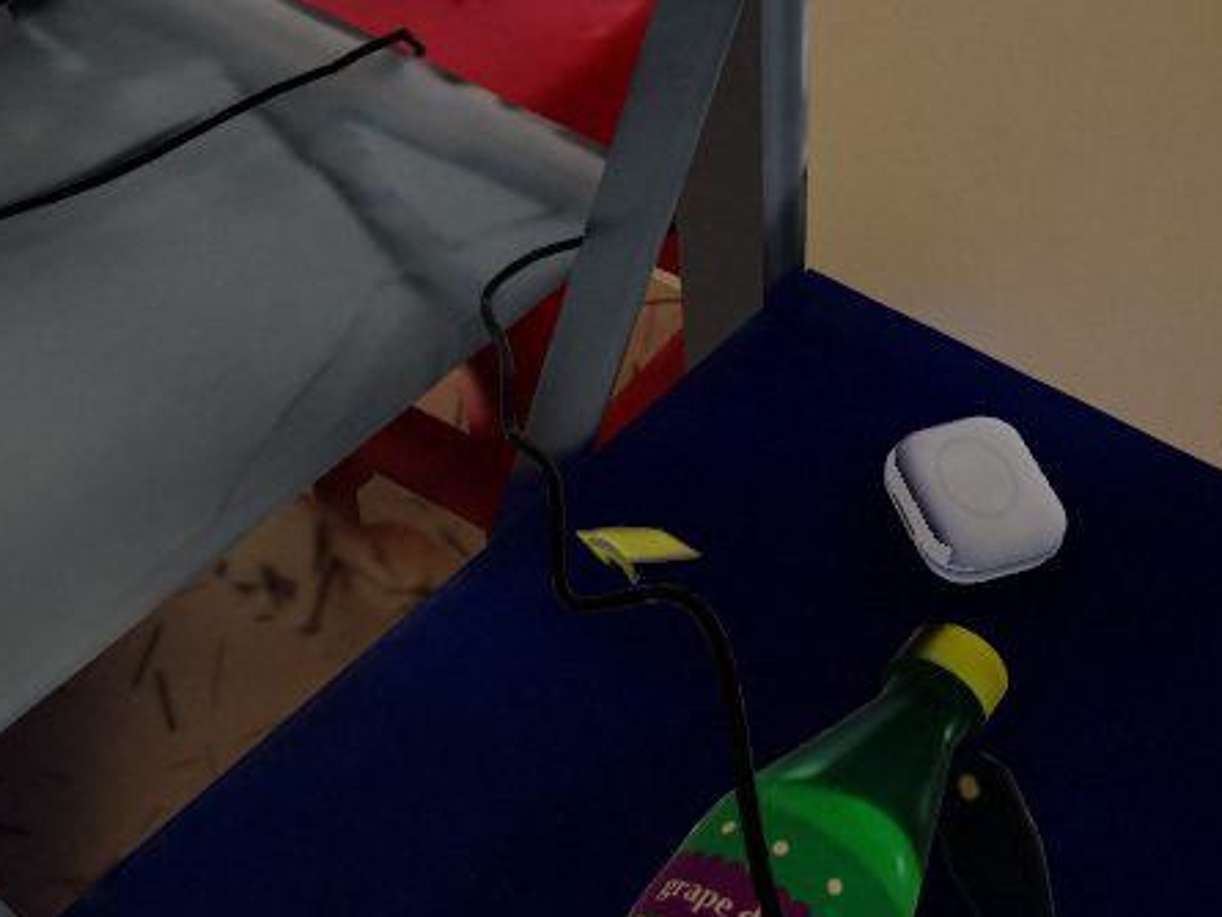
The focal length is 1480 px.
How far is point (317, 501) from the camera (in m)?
1.48
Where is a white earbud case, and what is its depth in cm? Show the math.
Location: (957, 498)
Edge pixels: (909, 532), (1037, 468)
Size in pixels = sqrt((1037 - 909)^2 + (532 - 468)^2) = 143 px
Real size: about 4.6 cm
Distance = focal length * real size / size in pixels = 1480 * 4.6 / 143 = 47.6 cm
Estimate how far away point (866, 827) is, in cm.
36.8
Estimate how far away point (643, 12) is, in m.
1.06
